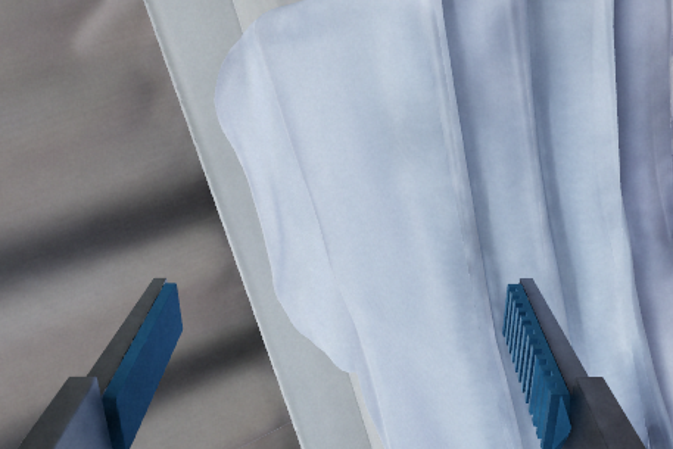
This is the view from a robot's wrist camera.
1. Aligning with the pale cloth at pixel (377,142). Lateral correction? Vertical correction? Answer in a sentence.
In the plane at right angles to the fingers, the tool must move to align with the pale cloth at pixel (377,142) by 10 mm to the right and 34 mm up.
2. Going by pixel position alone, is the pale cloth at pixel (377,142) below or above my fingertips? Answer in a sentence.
The pale cloth at pixel (377,142) appears above the fingertips in the frame.
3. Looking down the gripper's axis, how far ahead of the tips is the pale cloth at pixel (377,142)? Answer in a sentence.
Counting only the direction the gripper points, the pale cloth at pixel (377,142) is ahead of the jaw tips by 44 mm.
